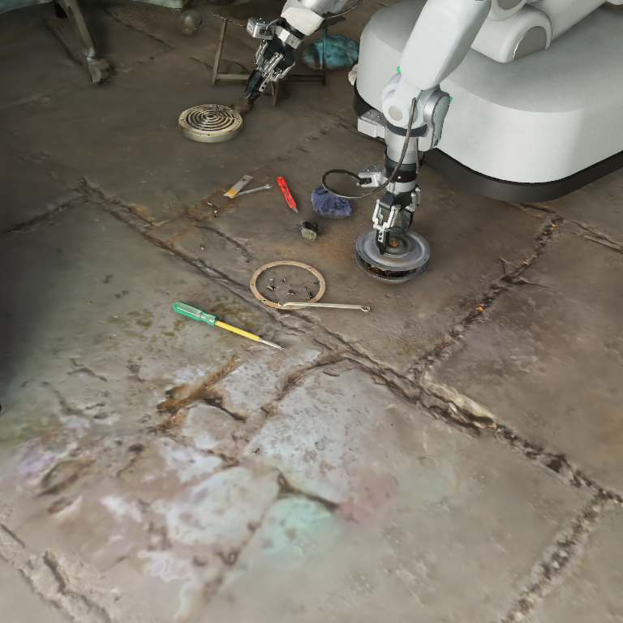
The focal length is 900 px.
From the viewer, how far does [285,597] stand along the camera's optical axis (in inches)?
47.12

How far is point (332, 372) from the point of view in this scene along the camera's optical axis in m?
1.509

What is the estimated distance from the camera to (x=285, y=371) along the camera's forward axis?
150.8cm

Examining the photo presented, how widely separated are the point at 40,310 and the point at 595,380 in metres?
0.966

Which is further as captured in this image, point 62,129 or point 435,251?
point 62,129

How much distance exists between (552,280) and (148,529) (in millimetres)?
911

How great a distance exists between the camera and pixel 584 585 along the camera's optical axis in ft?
4.050

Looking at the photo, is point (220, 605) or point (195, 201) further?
point (195, 201)

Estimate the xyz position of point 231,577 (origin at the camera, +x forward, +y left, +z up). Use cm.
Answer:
(121.4, 10.7, -35.8)

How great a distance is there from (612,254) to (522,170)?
25.1 cm

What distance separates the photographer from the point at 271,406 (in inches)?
57.04

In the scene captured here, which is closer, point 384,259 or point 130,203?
point 384,259

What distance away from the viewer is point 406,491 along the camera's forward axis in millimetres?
1335

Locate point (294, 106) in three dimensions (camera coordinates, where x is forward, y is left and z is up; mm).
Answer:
(2190, 40, 496)

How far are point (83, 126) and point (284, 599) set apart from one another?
1.283 metres

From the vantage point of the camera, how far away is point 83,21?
2221 millimetres

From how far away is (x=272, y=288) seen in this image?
166.5 centimetres
